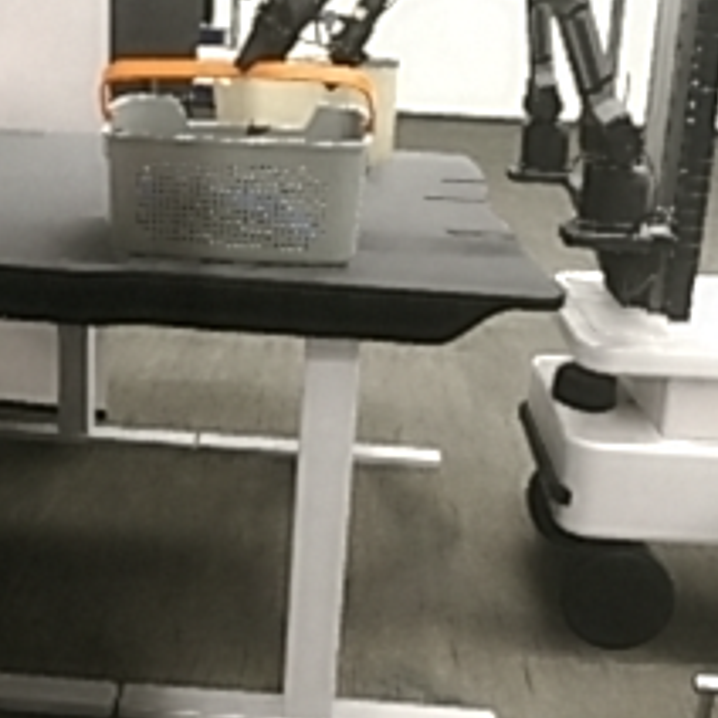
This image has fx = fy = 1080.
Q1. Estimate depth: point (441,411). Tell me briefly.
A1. I'd estimate 9.9 feet.

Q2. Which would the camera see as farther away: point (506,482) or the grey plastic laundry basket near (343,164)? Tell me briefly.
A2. Point (506,482), by depth.

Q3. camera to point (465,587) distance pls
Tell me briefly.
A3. I'd estimate 7.1 feet.

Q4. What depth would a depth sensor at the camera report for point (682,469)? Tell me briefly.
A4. Estimated at 6.1 feet.

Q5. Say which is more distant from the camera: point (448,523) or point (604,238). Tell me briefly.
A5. Point (448,523), I'd say.

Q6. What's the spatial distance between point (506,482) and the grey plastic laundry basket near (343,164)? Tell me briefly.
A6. About 4.5 feet.

